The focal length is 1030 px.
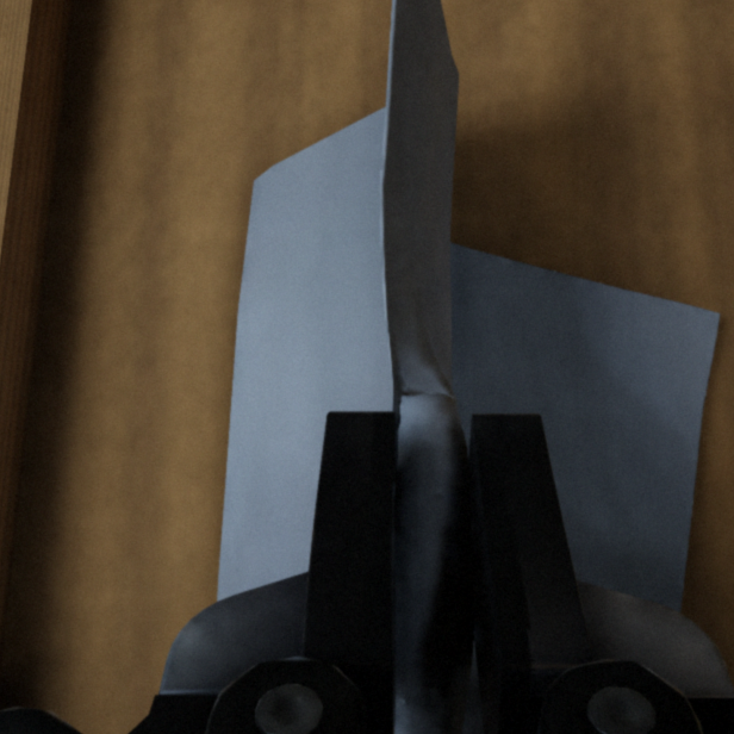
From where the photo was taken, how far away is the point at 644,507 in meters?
0.177

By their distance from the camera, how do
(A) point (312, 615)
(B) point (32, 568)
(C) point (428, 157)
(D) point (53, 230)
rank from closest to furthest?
1. (A) point (312, 615)
2. (C) point (428, 157)
3. (B) point (32, 568)
4. (D) point (53, 230)

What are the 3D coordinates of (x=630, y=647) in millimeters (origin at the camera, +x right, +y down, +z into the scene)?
(23, 24, 89)

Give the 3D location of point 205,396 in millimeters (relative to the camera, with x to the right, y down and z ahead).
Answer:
(-31, 6, 200)

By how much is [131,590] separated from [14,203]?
0.079 meters

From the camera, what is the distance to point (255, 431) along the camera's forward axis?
7.43 inches

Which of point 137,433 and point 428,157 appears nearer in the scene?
point 428,157

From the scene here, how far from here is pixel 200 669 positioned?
88 mm

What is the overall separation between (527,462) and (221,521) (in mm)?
98

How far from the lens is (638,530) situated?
0.577ft

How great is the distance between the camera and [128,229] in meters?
0.215

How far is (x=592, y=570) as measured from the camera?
176 mm

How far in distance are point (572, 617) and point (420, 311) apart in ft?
0.210

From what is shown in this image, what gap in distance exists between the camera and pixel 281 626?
92mm

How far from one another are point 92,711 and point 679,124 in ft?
0.511

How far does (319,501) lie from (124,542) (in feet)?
0.339

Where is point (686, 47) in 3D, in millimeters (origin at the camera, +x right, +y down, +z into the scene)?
(64, -64, 205)

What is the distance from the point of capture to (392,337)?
5.26 inches

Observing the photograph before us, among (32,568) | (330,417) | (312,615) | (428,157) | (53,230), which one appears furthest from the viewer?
(53,230)

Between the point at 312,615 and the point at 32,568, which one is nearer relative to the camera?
the point at 312,615

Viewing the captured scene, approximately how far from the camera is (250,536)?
0.183m

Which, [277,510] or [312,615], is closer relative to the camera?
[312,615]

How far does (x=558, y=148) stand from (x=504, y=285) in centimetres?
3.1
